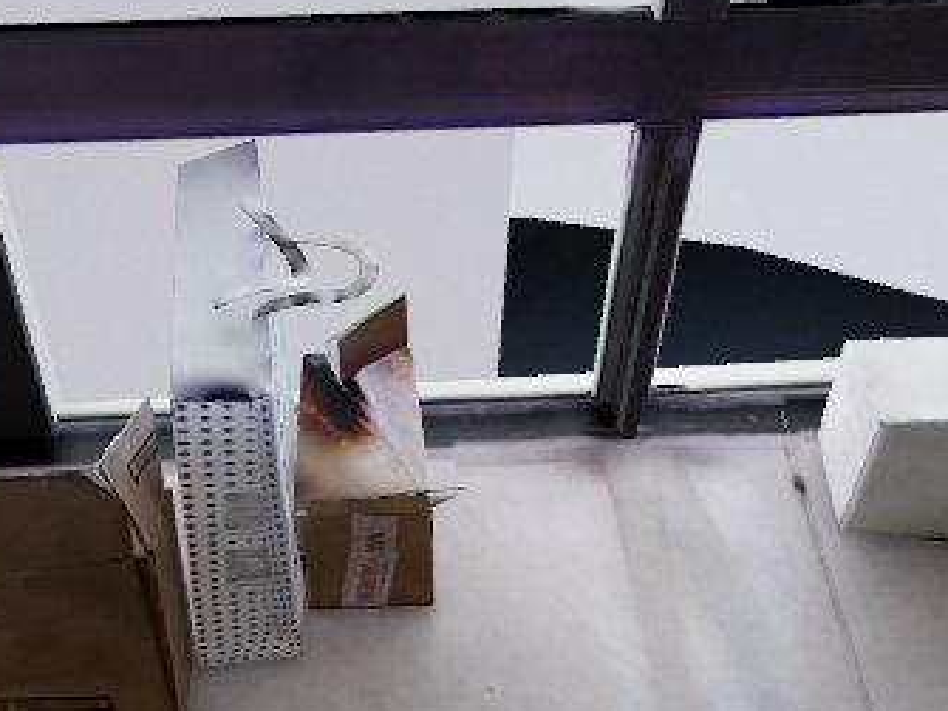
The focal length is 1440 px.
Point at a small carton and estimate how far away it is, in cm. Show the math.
Pixel: (352, 542)
Edge pixels: (379, 306), (379, 608)
Size in the image = 608 − 306 = 302 px
Real size ≈ 31.2 cm
Depth = focal length × real size ÷ size in the image = 1440 × 31.2 ÷ 302 = 148.8 cm
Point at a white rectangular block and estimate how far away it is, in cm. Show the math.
Pixel: (932, 460)
Edge pixels: (931, 337), (931, 540)
Size in the image = 540 − 337 = 203 px
Real size ≈ 22.0 cm
Depth = focal length × real size ÷ size in the image = 1440 × 22.0 ÷ 203 = 156.1 cm
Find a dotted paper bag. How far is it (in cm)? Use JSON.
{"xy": [258, 599], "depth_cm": 137.8}
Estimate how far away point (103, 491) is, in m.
1.12
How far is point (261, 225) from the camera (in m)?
1.27
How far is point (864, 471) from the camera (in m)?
1.50
